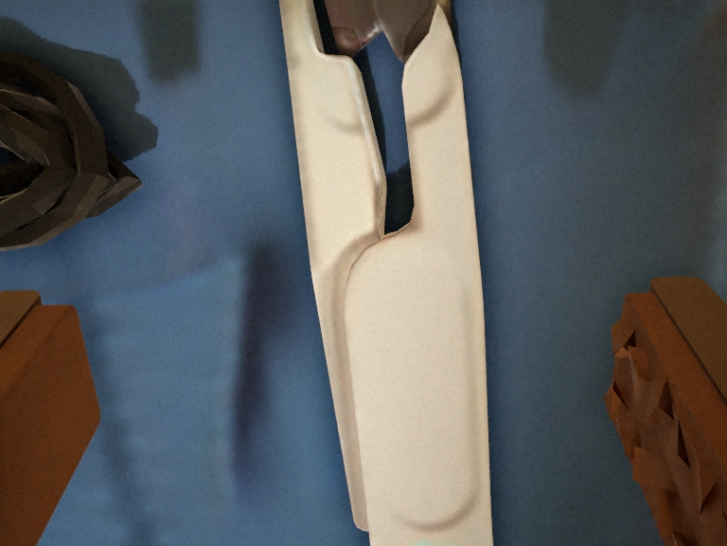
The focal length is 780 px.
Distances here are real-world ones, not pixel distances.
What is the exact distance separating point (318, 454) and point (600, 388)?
1.58 inches

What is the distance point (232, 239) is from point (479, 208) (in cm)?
3.4

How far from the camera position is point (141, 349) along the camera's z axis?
0.112 m

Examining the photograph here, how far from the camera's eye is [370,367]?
0.323 ft

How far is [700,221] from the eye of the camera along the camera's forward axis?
0.335 feet

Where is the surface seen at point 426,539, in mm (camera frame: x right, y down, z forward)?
(8, 34, 100)

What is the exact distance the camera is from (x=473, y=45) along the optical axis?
103 mm

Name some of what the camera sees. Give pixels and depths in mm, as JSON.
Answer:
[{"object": "white thread snips", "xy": [388, 428], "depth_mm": 99}]

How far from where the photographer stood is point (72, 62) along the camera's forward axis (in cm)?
10.8

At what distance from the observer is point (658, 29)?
10.0 centimetres

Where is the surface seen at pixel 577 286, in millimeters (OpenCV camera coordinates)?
(29, 2, 105)

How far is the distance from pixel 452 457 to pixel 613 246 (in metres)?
0.035

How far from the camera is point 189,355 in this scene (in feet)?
0.364

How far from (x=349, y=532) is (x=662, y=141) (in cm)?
6.9

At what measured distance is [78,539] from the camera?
11.6 centimetres
